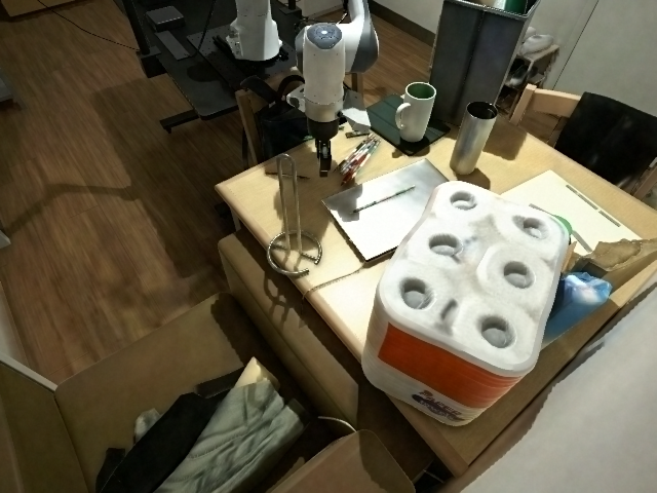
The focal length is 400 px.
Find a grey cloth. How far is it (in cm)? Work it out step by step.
Location: (225, 443)
Opposite edges: (203, 430), (265, 476)
Size in the image = √((265 − 203)² + (476 − 430)²) = 77 px
Actual size ≈ 18.5 cm
Depth = focal length × actual size / size in the image = 400 × 18.5 / 77 = 96.1 cm
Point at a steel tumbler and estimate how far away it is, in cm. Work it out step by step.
Location: (474, 112)
Opposite edges: (460, 174), (485, 101)
Size in the image = √((485 − 460)² + (174 − 101)²) = 77 px
Actual size ≈ 20.1 cm
Depth = focal length × actual size / size in the image = 400 × 20.1 / 77 = 104.4 cm
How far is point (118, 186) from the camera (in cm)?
215.6
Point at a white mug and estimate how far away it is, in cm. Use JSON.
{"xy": [413, 105], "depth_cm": 111.2}
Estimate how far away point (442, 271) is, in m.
0.600
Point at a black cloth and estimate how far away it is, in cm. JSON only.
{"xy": [160, 442], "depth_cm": 91.1}
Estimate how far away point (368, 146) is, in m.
1.211
